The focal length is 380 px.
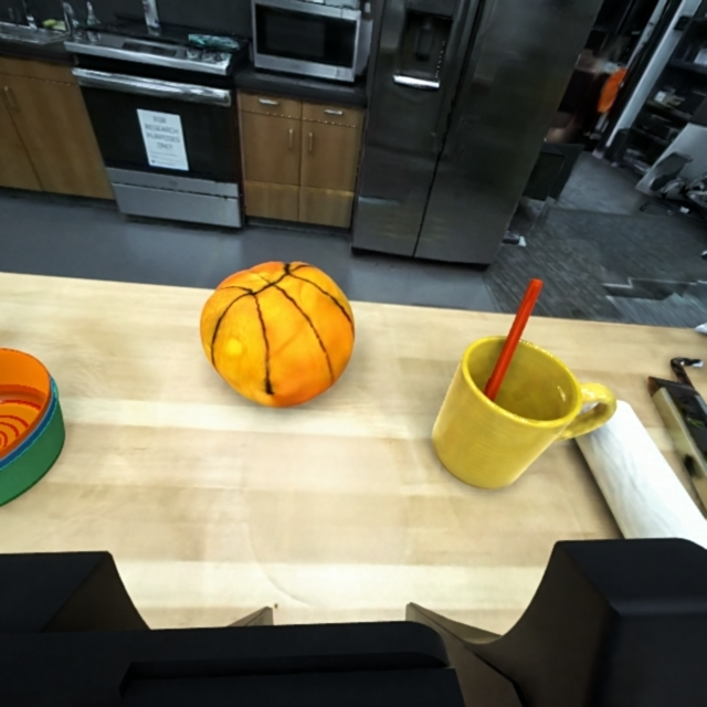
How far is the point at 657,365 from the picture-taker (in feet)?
1.521

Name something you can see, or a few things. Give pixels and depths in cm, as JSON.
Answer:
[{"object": "green bowl", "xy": [45, 456], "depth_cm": 27.2}, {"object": "orange pumpkin", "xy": [272, 305], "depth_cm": 29.5}, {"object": "red plastic stick", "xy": [523, 317], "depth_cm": 28.4}, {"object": "yellow mug", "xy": [544, 407], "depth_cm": 31.0}]

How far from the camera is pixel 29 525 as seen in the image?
261 millimetres

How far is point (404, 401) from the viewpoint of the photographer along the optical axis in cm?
37.7

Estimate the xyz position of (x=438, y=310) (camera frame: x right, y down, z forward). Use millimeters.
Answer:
(109, -55, 490)

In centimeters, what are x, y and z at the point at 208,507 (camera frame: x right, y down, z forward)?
(-10.8, 11.5, 28.3)

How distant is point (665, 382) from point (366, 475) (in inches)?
14.01

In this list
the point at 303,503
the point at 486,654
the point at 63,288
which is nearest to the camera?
the point at 486,654

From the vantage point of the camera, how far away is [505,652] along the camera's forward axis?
0.064 meters

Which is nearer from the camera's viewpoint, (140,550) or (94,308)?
(140,550)

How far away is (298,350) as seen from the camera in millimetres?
300

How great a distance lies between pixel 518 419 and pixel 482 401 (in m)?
0.025

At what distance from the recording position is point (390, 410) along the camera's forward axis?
1.204 ft

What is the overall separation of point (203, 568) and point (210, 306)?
0.623ft

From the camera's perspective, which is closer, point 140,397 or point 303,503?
point 303,503

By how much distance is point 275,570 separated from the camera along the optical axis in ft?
0.848

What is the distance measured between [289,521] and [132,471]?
0.131m

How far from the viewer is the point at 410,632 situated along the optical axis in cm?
3.6
